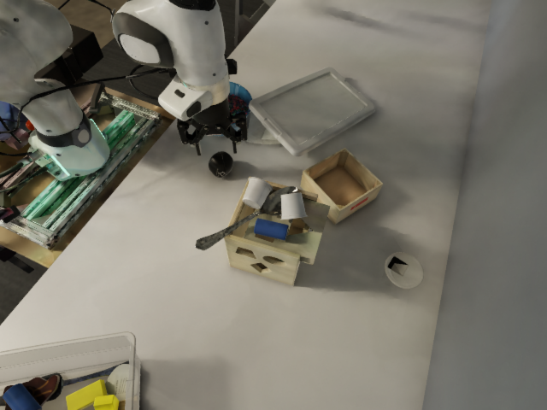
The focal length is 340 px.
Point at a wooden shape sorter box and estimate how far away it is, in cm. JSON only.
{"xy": [242, 259], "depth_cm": 65.7}
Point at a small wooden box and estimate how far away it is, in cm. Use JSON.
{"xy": [342, 180], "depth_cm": 84.0}
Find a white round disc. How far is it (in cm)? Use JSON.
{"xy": [400, 275], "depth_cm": 71.3}
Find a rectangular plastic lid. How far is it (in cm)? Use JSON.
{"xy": [297, 113], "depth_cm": 89.6}
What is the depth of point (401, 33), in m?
1.199
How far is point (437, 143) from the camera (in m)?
0.921
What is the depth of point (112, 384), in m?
0.583
